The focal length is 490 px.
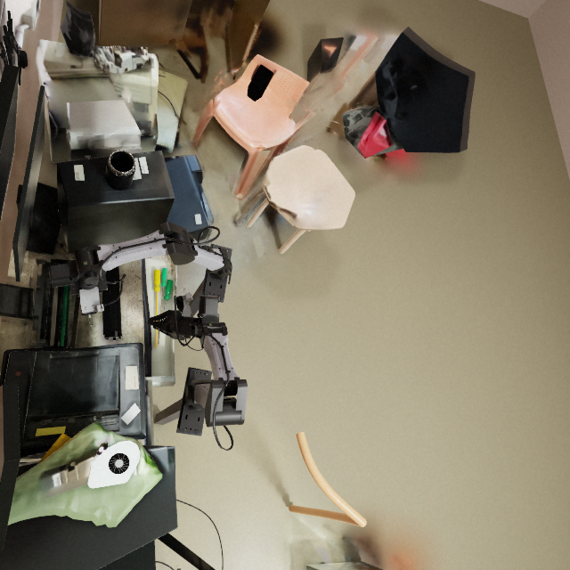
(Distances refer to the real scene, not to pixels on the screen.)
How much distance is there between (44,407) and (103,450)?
0.303 m

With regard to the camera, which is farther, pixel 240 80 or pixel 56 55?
pixel 240 80

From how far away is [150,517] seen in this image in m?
1.144

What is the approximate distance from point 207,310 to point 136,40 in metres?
2.130

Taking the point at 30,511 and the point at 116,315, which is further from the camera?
the point at 116,315

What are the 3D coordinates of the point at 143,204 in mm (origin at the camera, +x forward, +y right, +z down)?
(1431, -409, -234)

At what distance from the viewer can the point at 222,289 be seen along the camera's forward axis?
1754 mm

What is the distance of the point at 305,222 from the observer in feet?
7.833

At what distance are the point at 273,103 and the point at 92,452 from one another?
2.147 m

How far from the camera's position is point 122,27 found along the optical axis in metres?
2.700

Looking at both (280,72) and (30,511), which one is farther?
(280,72)

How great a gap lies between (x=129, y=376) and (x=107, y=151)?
0.666m

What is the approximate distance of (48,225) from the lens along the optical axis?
5.276ft

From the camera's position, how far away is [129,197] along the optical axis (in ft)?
4.585

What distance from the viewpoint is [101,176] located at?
138.6 cm

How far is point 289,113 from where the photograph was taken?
106.09 inches

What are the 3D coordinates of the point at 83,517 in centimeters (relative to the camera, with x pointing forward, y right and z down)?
(107.6, -44.0, 50.6)
